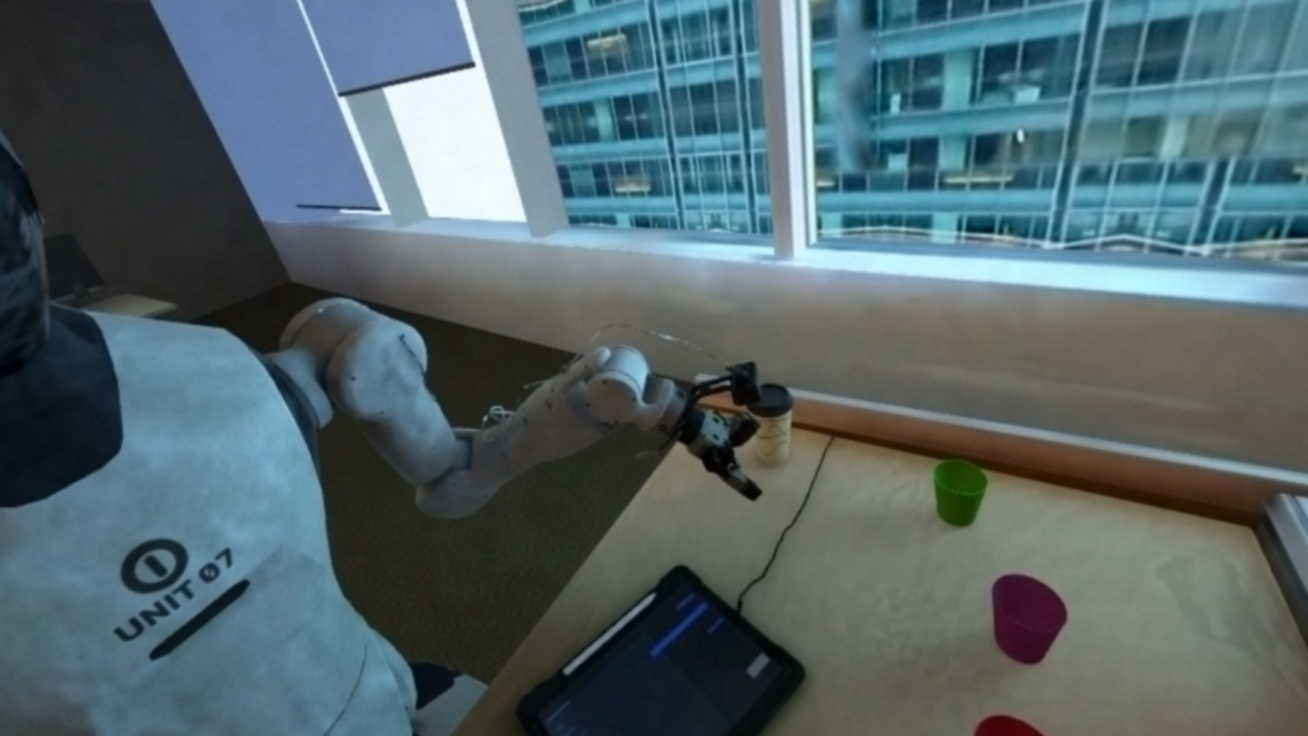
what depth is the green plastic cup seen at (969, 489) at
Roughly 35 inches from the viewpoint.
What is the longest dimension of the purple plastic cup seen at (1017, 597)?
Estimated 4 inches.
